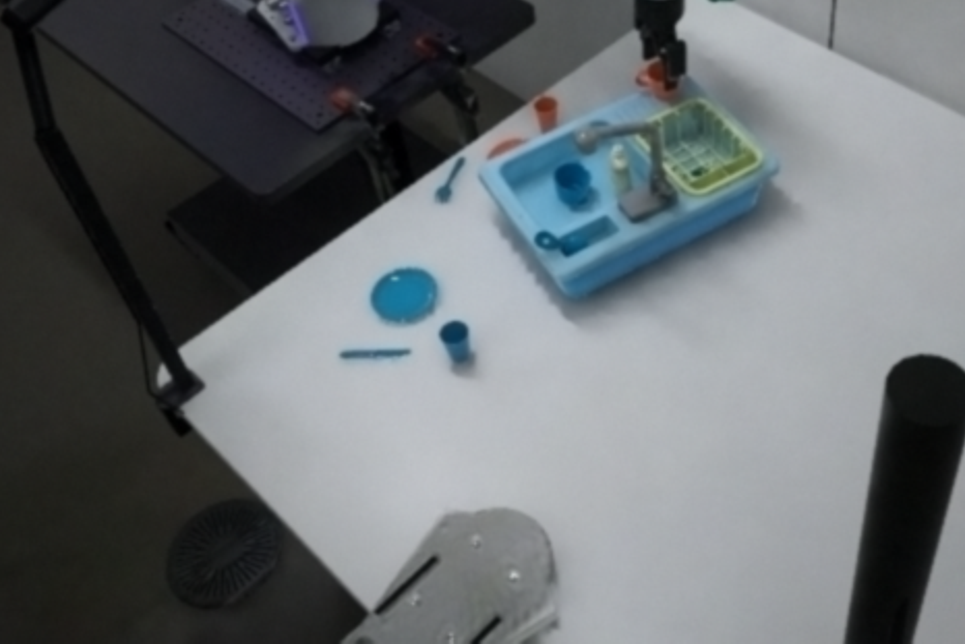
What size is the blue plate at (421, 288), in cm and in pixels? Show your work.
Real span ≈ 9.8 cm
Edge pixels: (371, 294), (436, 294)
Span in pixels = 436 - 371 = 65 px
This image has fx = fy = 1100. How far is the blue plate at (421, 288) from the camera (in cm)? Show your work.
Depth = focal length * real span / span in pixels = 1100 * 9.8 / 65 = 165.8 cm
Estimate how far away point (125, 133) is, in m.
2.916
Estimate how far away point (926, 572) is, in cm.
36.4
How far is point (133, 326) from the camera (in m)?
2.471
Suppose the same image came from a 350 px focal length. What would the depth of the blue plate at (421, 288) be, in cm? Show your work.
Depth = focal length * real span / span in pixels = 350 * 9.8 / 65 = 52.8 cm
